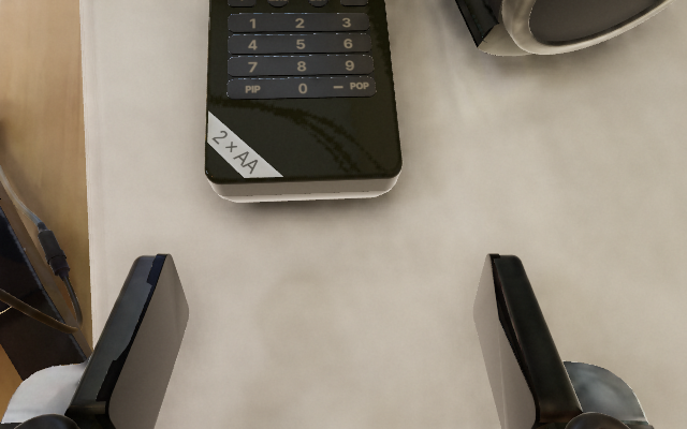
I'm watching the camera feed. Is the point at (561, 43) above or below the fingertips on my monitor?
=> Above
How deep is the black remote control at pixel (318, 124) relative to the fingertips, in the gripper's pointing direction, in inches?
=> 1.4 in
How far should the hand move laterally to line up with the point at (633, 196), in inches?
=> 4.0 in to the right
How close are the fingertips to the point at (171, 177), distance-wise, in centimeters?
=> 6.8 cm
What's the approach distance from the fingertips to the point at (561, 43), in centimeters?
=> 6.7 cm
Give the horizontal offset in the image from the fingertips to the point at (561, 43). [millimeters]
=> 72 mm to the right
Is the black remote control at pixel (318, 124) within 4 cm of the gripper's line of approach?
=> Yep
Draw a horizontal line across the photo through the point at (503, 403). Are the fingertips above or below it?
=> Above
